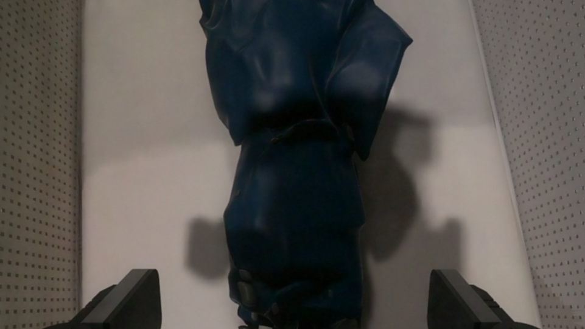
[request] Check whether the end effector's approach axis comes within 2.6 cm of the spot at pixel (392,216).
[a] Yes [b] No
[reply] [b] No
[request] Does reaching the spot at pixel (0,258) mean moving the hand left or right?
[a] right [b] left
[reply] [b] left
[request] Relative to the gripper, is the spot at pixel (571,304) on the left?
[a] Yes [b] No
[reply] [b] No
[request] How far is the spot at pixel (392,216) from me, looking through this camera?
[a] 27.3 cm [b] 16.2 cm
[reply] [a] 27.3 cm
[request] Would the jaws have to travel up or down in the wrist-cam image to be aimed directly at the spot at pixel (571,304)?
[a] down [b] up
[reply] [a] down
